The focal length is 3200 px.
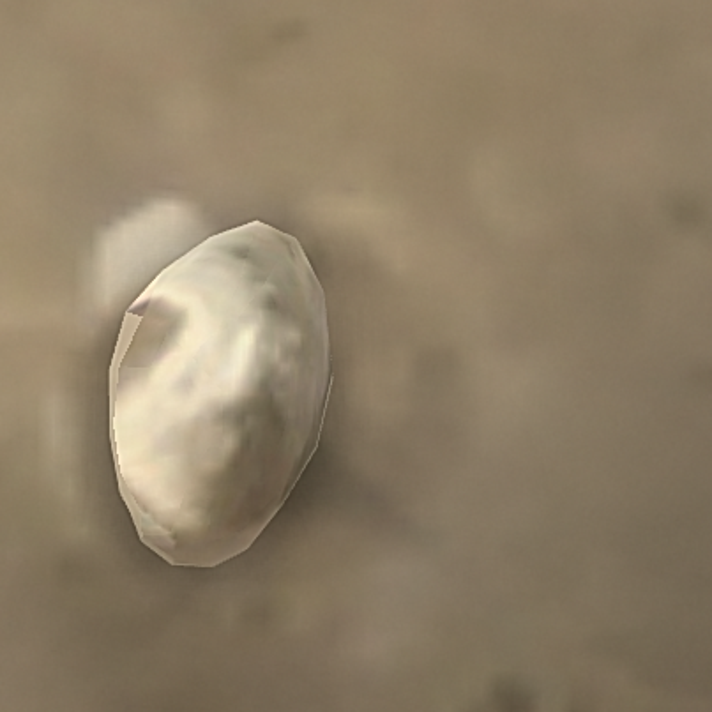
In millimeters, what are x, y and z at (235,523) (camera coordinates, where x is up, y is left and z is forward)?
(-33, 24, 627)

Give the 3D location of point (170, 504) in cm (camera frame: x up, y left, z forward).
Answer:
(-2.9, 3.6, 62.5)

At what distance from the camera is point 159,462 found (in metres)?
0.624

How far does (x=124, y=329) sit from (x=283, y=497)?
0.046 m

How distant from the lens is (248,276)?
0.629 metres

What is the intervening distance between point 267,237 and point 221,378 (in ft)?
0.118

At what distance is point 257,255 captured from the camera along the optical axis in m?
0.635

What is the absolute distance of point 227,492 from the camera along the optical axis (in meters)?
0.623

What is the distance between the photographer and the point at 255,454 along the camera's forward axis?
0.624m

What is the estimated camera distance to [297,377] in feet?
2.067

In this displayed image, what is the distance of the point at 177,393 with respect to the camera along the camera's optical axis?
622 millimetres

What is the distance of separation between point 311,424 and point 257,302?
2.8 centimetres

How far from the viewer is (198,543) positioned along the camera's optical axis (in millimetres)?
629
